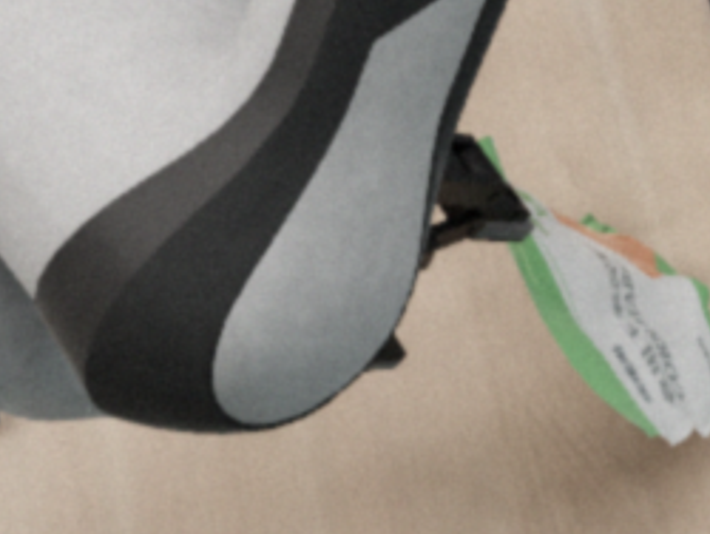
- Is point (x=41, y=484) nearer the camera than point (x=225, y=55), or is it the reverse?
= point (x=225, y=55)
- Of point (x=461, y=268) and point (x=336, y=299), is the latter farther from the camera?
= no
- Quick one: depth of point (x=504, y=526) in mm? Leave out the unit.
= 913
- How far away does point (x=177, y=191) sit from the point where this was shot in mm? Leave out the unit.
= 448
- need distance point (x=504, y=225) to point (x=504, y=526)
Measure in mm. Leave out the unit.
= 220
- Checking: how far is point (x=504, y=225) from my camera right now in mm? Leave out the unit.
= 740
